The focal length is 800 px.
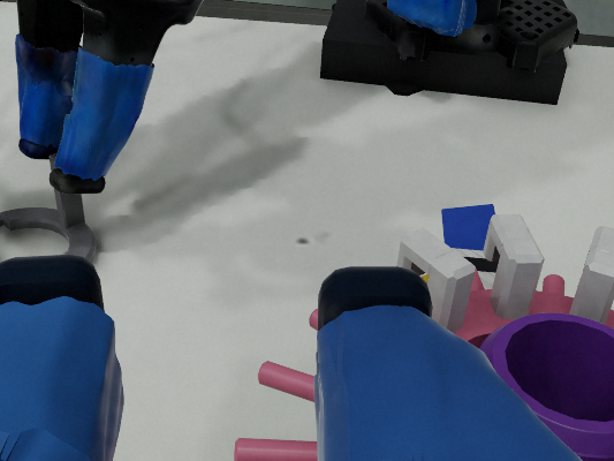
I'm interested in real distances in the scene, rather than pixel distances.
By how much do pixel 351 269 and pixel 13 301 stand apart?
0.101 feet

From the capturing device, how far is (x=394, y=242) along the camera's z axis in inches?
12.08

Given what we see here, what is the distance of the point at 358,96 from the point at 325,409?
354 mm

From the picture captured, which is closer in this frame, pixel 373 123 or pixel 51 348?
pixel 51 348

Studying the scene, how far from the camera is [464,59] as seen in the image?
15.89 inches

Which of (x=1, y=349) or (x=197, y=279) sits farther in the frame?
(x=197, y=279)

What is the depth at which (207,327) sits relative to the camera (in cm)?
26.3

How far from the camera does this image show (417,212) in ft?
1.064

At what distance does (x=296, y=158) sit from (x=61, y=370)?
29.4cm

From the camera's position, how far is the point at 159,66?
16.71 inches

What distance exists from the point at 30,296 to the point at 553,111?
36.9 centimetres

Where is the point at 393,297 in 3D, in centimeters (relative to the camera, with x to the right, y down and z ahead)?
(0.8, 0.6, 7.1)

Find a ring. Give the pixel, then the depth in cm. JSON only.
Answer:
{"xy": [69, 224], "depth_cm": 29.4}

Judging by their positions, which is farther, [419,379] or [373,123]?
[373,123]

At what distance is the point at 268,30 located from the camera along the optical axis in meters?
0.472

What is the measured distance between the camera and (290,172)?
1.130 ft

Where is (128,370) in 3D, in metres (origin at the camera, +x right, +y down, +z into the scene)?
(-0.055, 0.043, 0.246)

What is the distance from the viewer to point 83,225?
296 millimetres
